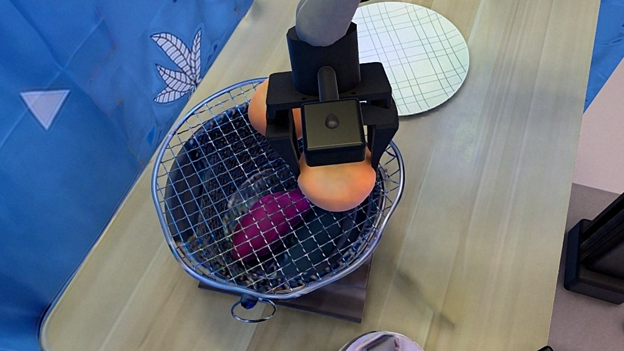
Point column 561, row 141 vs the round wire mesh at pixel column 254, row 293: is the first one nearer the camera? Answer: no
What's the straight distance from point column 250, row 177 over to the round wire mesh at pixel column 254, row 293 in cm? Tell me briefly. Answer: Close to 22.0 centimeters.
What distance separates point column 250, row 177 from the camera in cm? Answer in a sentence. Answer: Point column 250, row 177 sits about 62.0 centimeters away.
